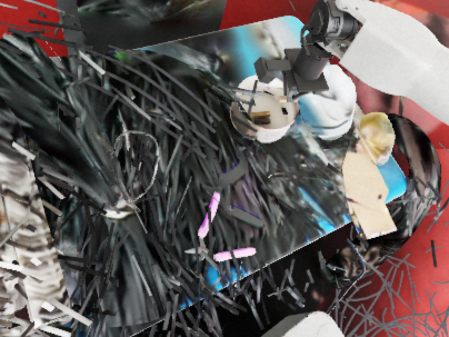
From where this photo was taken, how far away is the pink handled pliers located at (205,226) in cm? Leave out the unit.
73.1
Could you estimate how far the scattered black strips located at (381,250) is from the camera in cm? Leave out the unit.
108.9
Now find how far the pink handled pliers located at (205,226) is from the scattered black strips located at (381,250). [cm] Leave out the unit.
61.9
